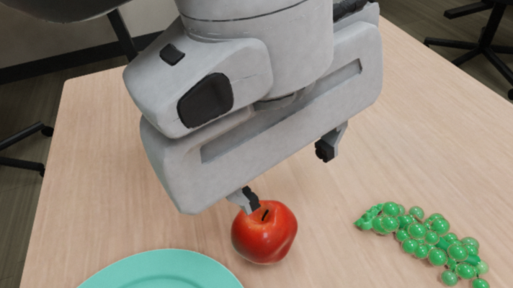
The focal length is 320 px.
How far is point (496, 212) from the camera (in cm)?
39.3
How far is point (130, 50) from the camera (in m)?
1.85
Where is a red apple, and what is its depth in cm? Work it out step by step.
Location: (250, 235)
Opposite edges: (248, 260), (278, 200)
Size in the image = √((278 − 248)² + (260 − 200)²) = 67 px
Actual size ≈ 7.1 cm
Distance = focal length × actual size ÷ size in the image = 320 × 7.1 ÷ 67 = 33.9 cm
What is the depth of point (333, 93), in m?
0.24
